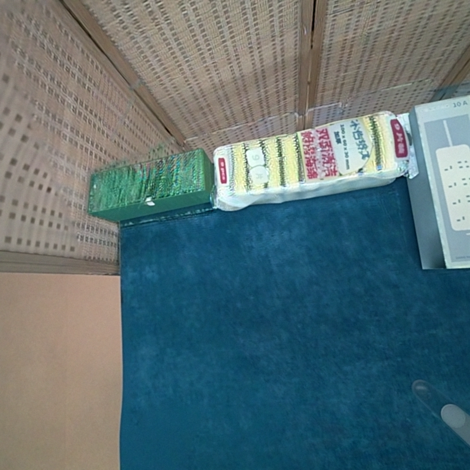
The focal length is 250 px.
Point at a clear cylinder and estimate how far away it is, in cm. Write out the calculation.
Pixel: (448, 408)
Edges: (438, 418), (453, 401)
Size in the image = √((453 - 438)² + (418 - 401)²) = 23 px
Real size ≈ 2.0 cm
Depth = focal length × real size / size in the image = 250 × 2.0 / 23 = 21.7 cm
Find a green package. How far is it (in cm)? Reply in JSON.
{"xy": [197, 197], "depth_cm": 46.9}
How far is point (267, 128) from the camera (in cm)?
99.3
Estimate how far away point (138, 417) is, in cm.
47.3
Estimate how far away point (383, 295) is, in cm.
41.4
